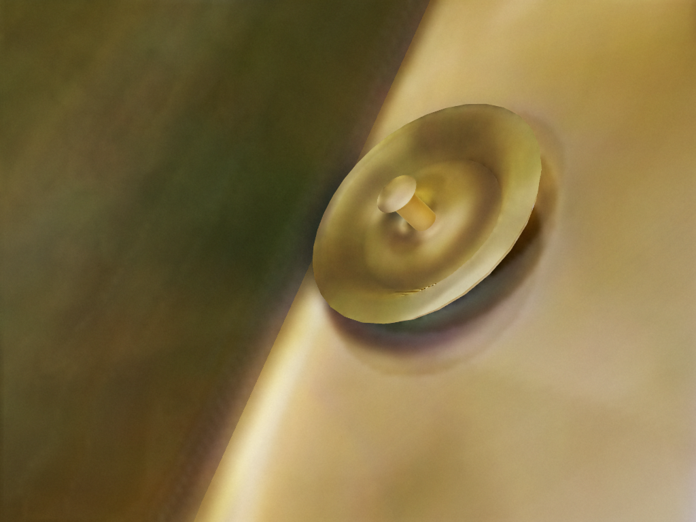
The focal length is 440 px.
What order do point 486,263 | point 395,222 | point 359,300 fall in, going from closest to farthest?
point 486,263
point 359,300
point 395,222

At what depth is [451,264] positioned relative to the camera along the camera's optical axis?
12.3 cm

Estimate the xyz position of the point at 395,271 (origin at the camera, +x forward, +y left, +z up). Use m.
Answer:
(0.136, -0.015, -0.003)

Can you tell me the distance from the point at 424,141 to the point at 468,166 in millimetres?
20

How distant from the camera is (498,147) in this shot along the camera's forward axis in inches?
4.94

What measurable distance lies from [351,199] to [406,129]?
0.104ft

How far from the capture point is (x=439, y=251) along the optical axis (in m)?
0.13

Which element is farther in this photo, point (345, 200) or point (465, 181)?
point (345, 200)

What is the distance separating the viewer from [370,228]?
6.11 inches

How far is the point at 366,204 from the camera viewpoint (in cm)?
16.0

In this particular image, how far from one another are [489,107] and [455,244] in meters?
0.04

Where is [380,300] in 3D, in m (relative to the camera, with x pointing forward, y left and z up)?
(0.121, -0.009, -0.011)

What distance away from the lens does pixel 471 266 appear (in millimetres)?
107

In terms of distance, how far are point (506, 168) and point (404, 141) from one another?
44mm

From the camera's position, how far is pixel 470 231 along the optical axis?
12.5 cm

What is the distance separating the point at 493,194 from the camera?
0.13m

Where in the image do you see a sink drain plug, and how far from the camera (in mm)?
[370,235], 153 mm

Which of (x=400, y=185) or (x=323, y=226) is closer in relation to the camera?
(x=400, y=185)
